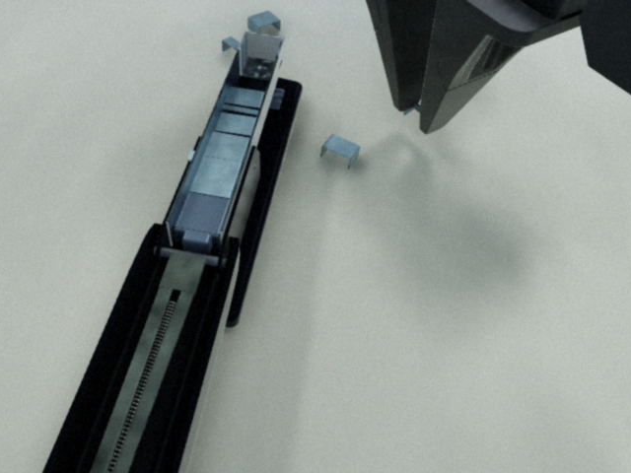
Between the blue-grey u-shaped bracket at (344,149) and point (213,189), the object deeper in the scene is the blue-grey u-shaped bracket at (344,149).
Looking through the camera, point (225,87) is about 18.4 cm away.
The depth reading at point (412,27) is 19.1 cm.
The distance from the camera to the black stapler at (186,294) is 13.8 cm.
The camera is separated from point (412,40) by 19.6 cm.
